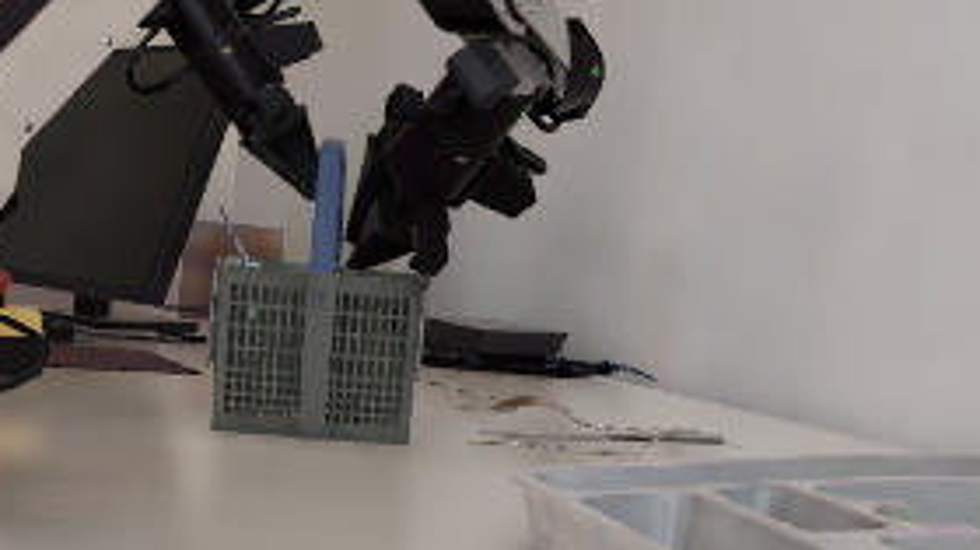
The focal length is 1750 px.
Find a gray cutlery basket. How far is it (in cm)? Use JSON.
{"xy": [355, 327], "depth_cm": 130.1}
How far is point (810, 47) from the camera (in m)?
1.803
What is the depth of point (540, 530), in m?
0.862
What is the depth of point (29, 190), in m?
2.277
